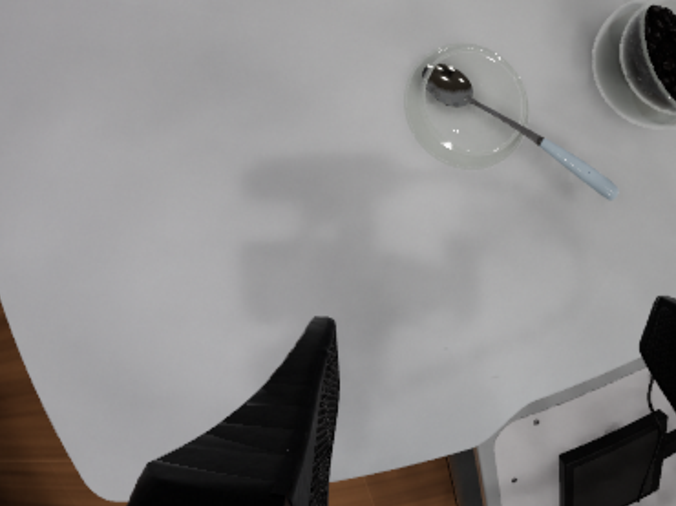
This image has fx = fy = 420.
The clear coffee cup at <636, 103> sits 0.216 m from the gripper's fingertips.
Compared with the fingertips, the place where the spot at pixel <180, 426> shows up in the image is lower.
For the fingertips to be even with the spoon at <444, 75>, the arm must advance 0.194 m.
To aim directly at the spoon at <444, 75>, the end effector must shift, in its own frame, up.
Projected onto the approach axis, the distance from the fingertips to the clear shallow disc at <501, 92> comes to 0.196 m.
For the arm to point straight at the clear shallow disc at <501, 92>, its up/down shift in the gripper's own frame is 0.058 m up.
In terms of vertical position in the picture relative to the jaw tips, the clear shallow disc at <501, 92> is further up.
